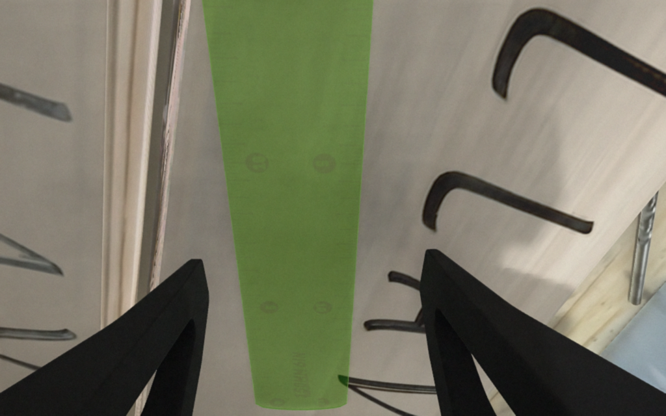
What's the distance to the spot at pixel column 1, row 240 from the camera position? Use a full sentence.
The range from the camera to the spot at pixel column 1, row 240 is 12 cm.
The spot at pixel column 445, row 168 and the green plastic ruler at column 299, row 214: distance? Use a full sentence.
The spot at pixel column 445, row 168 and the green plastic ruler at column 299, row 214 sit about 4 cm from each other.
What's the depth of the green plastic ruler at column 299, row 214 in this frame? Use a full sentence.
Looking through the camera, the green plastic ruler at column 299, row 214 is about 12 cm away.
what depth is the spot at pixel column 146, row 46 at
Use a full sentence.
The distance between the lens and the spot at pixel column 146, row 46 is 10 cm.
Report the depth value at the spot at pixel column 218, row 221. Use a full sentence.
Along the camera's viewing axis, the spot at pixel column 218, row 221 is 12 cm out.
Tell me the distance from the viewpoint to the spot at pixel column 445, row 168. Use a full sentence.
The spot at pixel column 445, row 168 is at a depth of 11 cm.
